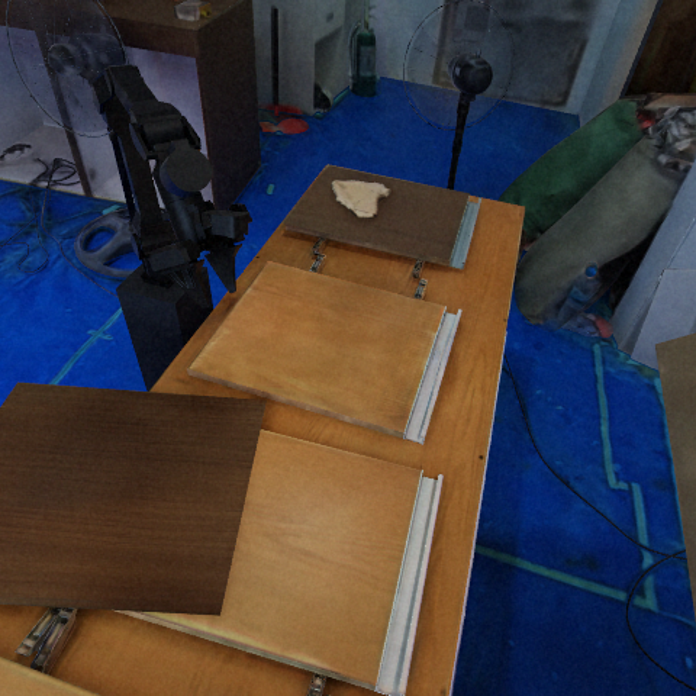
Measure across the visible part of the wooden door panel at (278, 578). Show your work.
Actual span ≈ 32.1 cm
Edge pixels: (259, 655), (313, 442)
Apparent span = √((313 - 259)² + (655 - 442)²) = 220 px
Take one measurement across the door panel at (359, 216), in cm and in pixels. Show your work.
Actual span ≈ 46.2 cm
Edge pixels: (297, 202), (470, 242)
Apparent span = √((470 - 297)² + (242 - 202)²) = 178 px
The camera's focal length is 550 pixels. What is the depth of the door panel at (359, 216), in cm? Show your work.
Distance from the camera = focal length · actual span / apparent span = 550 · 46.2 / 178 = 142.8 cm
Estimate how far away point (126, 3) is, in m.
2.09
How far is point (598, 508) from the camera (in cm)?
161.7
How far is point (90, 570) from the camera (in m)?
0.72
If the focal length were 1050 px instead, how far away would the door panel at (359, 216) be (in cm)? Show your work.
Distance from the camera = focal length · actual span / apparent span = 1050 · 46.2 / 178 = 272.5 cm
